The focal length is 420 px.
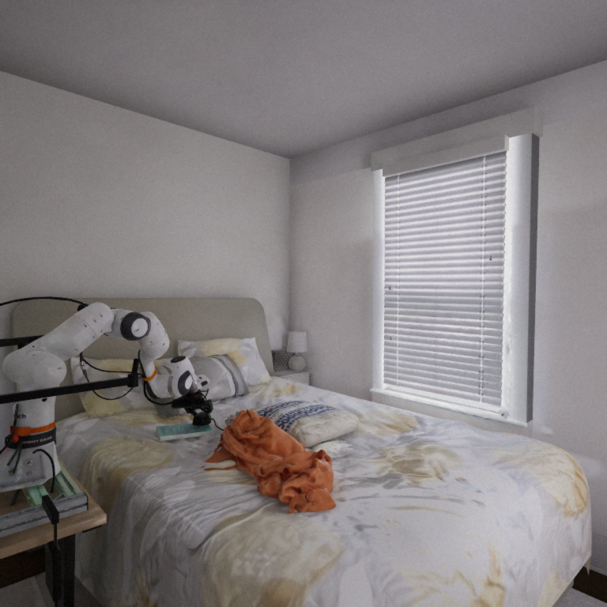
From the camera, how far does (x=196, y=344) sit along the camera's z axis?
276.7 cm

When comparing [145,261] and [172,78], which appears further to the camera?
[145,261]

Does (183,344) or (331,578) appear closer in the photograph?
(331,578)

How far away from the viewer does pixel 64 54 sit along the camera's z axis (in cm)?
208.2

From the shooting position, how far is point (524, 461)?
65.13 inches

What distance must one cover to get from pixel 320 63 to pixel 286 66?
0.576 ft

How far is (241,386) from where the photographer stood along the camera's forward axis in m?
2.663

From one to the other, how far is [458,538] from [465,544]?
0.024 metres

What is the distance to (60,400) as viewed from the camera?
2.289 m

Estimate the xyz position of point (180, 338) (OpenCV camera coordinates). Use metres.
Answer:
(-0.823, 0.235, 2.841)

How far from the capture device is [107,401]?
2.247 metres

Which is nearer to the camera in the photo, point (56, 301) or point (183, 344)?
point (56, 301)

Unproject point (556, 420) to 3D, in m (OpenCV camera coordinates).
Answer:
(1.350, 0.625, 2.261)

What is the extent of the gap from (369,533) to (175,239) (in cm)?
238.6

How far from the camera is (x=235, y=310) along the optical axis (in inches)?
125.97

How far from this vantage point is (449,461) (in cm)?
160.3

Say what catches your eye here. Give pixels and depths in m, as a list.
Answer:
- orange blanket (288,465): 1.423 m
- teal book (175,431): 1.920 m
- bedside lamp (295,364): 3.496 m

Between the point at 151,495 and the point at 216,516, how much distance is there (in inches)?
11.14
